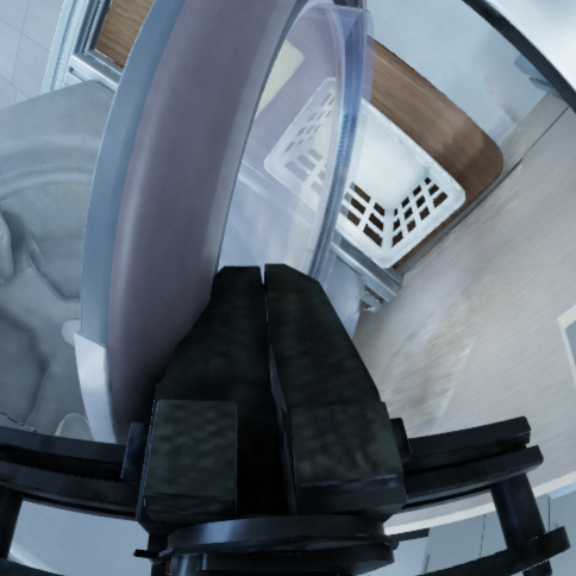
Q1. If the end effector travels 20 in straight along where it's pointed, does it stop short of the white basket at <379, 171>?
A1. No

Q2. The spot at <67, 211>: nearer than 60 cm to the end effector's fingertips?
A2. Yes

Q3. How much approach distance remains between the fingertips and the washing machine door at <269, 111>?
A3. 2.1 cm

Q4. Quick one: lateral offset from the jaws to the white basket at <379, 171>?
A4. 12.8 cm to the right

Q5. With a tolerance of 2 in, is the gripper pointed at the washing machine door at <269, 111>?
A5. Yes

